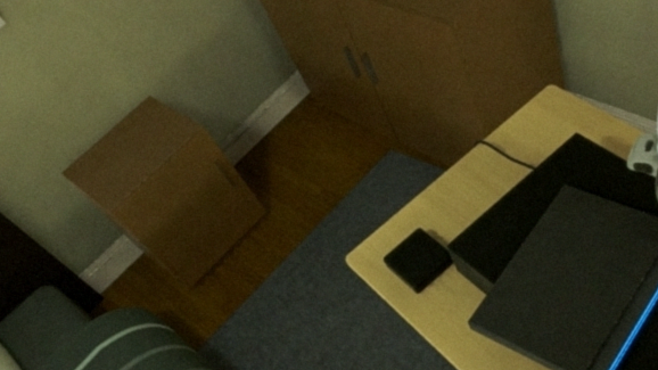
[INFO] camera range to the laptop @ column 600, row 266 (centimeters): 128
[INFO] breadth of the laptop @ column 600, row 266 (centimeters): 26
